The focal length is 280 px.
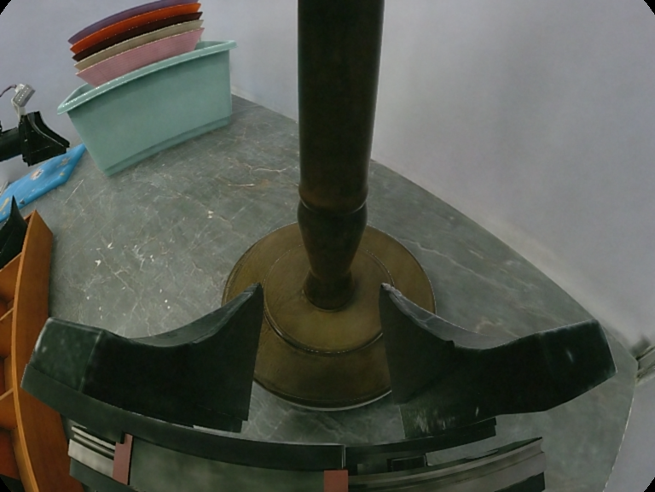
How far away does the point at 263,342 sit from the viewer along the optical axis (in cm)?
16.7

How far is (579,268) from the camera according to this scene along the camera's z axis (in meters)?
0.230

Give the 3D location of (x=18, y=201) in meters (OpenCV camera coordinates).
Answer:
(-0.635, -0.092, 0.302)

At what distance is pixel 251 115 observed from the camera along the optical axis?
0.462 m

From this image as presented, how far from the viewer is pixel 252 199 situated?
29.6 centimetres

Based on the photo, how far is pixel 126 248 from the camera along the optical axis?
0.805ft

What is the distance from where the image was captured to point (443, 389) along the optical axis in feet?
0.224

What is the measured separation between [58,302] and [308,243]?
0.966 ft

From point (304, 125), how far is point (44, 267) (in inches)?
14.21

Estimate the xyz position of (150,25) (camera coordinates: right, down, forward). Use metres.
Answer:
(-0.229, -0.285, 0.223)

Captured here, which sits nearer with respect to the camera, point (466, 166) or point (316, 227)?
point (316, 227)

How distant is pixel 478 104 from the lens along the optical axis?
0.248m

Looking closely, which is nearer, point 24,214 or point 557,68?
point 557,68

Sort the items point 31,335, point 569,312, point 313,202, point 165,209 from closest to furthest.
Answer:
point 313,202 → point 31,335 → point 569,312 → point 165,209

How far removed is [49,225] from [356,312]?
0.465m

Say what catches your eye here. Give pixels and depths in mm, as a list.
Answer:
- light green plastic bin (156, 124): 341 mm

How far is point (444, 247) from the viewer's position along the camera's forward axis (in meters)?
0.252

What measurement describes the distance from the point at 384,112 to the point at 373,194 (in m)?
0.145
